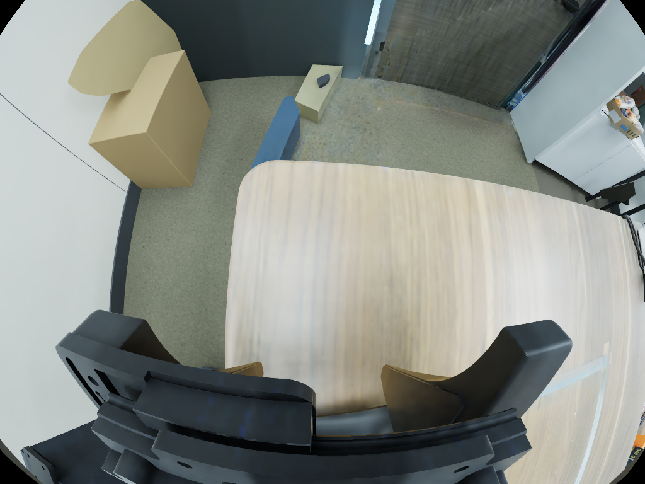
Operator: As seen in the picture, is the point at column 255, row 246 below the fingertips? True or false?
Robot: False.
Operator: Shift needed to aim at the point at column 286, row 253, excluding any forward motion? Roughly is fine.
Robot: Slide 3 centimetres to the left and 5 centimetres up.
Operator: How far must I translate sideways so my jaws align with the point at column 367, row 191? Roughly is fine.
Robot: 4 centimetres to the right or so.
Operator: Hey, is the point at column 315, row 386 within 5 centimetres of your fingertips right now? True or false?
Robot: true
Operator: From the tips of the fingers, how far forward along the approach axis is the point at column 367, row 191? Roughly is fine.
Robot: Around 11 centimetres to go.
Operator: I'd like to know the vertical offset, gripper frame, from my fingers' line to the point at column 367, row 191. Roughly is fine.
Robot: A correction of 9 centimetres up.
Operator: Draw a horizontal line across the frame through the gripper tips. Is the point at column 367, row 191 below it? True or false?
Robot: False.
